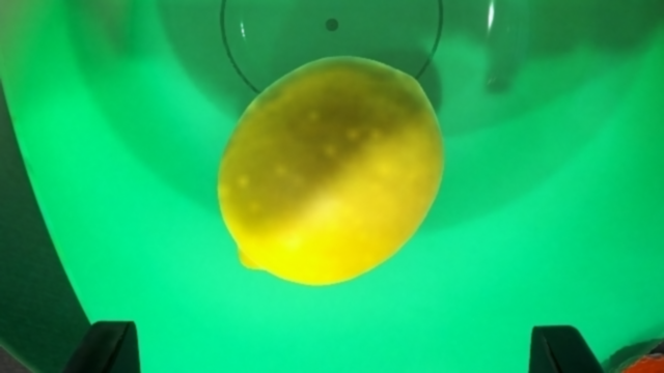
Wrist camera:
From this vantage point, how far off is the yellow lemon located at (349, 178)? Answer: approximately 172 millimeters
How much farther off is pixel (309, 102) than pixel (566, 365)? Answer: approximately 65 millimeters
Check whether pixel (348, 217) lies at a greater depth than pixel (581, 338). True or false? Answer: true
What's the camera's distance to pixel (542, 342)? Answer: approximately 118 millimeters
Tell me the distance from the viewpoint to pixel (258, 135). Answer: approximately 179 millimeters
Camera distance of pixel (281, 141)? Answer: approximately 174 millimeters
